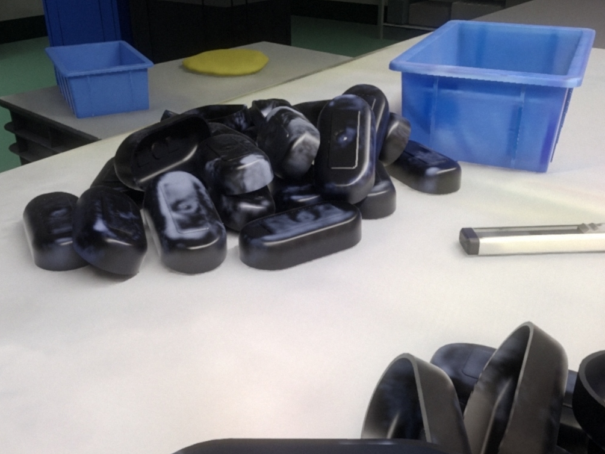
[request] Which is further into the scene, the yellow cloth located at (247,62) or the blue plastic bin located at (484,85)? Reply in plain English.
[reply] The yellow cloth.
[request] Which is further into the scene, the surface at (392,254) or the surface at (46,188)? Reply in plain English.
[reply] The surface at (46,188).
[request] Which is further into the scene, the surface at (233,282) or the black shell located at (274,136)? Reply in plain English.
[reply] The black shell located at (274,136).
